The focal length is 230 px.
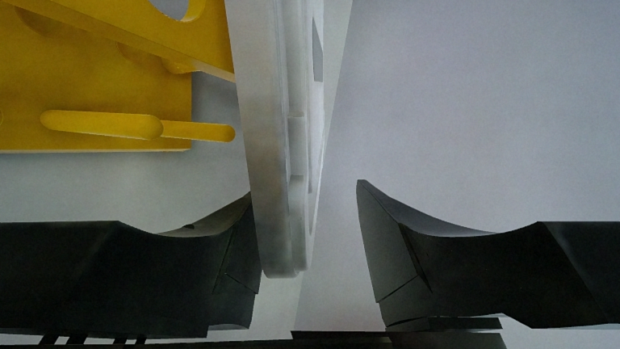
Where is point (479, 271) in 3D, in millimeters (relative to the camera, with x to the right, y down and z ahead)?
(33, 19, 45)

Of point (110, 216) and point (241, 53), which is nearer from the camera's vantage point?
point (241, 53)

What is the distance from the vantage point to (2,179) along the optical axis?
0.325 ft

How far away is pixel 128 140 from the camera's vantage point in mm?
128

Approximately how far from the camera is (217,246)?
73 millimetres

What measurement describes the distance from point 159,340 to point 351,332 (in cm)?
18.6

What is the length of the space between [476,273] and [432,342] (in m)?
0.03

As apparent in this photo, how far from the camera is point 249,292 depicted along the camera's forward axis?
0.11 meters

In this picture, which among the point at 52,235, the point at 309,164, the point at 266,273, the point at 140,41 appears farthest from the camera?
the point at 309,164

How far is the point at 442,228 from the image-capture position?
0.07 metres

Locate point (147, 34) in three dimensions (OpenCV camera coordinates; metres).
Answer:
(-0.042, -0.036, 0.059)

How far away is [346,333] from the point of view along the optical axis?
67mm

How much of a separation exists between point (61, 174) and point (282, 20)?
0.13 metres

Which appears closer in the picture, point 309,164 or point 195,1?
point 195,1

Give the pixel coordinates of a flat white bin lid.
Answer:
(285,148)

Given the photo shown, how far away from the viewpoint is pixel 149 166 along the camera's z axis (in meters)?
0.15

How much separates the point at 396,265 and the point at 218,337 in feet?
0.78

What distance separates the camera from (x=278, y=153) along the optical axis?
0.244ft
